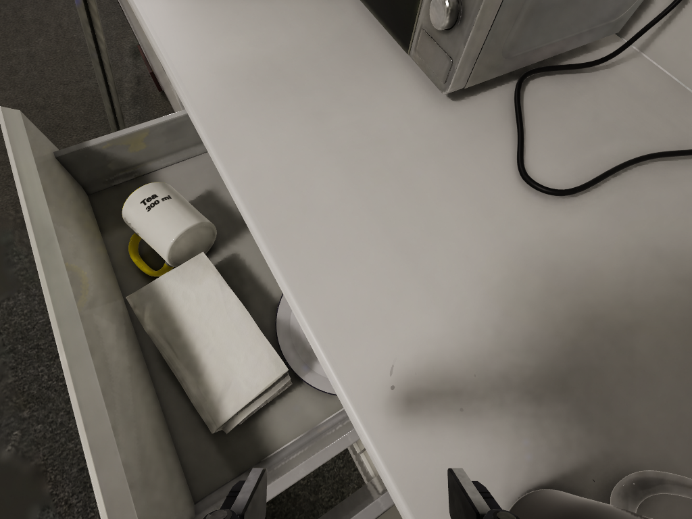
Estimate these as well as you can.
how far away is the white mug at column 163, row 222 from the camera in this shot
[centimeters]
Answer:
44.3 cm
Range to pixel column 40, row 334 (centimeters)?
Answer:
111.4 cm
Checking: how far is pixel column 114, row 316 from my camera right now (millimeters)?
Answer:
423 mm
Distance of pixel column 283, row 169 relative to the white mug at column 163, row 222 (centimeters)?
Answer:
20.3 cm
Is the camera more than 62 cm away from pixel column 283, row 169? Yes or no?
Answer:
No
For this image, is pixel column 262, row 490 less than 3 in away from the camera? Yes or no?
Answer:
No
